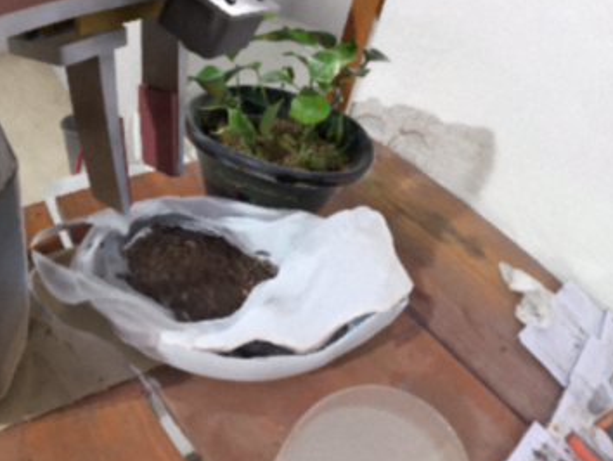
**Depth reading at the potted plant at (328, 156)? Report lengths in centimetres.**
Approx. 42.2 cm

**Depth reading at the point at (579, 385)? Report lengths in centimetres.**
Approx. 32.7 cm

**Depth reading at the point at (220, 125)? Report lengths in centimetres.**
Approx. 40.7 cm

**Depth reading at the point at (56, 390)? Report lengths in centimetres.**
Approx. 20.7 cm

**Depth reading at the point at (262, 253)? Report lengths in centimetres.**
Approx. 34.6 cm

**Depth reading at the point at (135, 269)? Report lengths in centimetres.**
Approx. 28.0 cm

